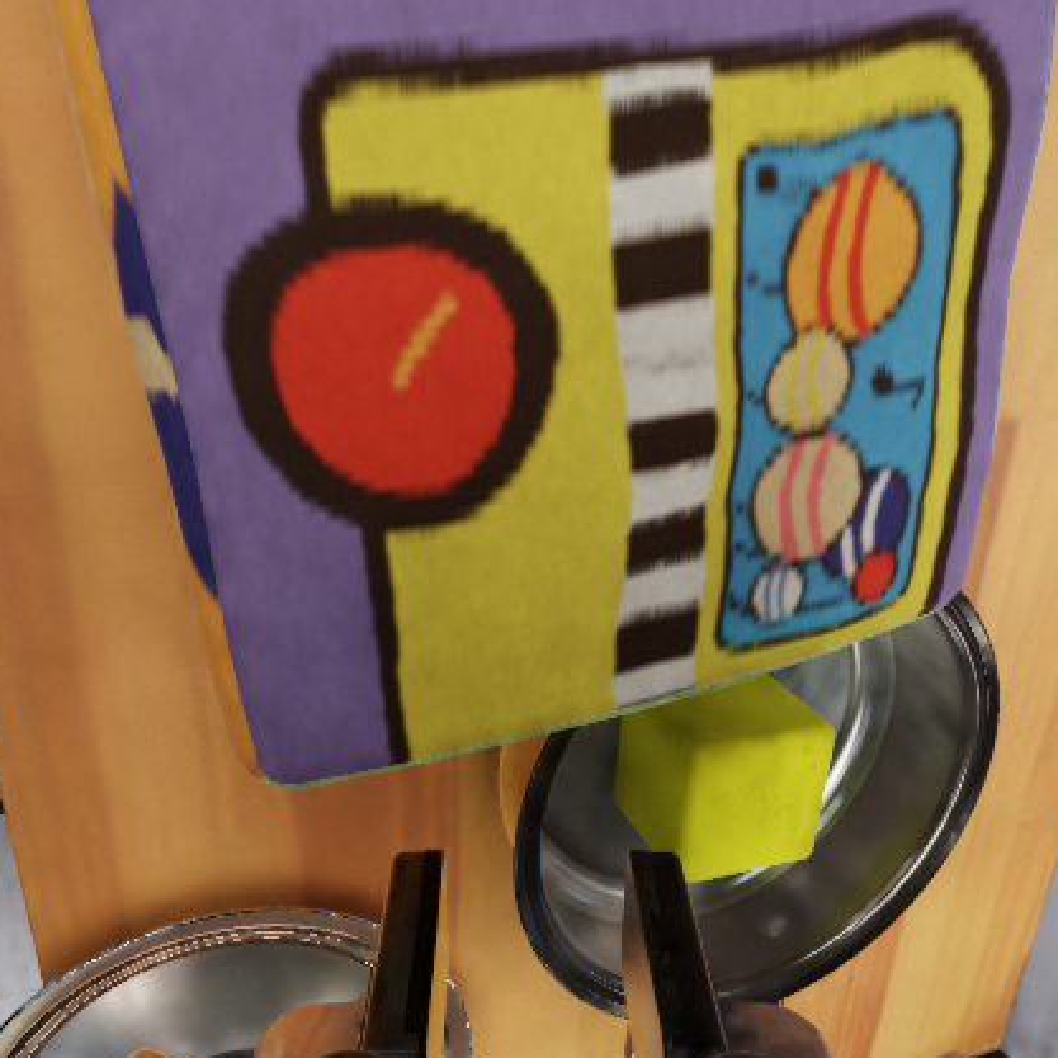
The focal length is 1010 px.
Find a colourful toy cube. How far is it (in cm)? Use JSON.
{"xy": [546, 219], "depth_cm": 7.5}
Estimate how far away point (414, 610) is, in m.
0.085
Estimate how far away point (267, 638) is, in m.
0.082
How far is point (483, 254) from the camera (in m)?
0.074
